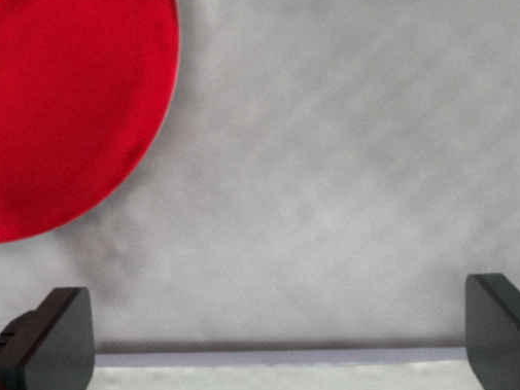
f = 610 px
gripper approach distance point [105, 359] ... 0.7 cm
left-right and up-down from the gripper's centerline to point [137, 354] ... 3.5 cm left / 1.7 cm down
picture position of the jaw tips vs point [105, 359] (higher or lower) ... Higher
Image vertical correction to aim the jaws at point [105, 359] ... Down
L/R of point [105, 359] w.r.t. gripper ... Left
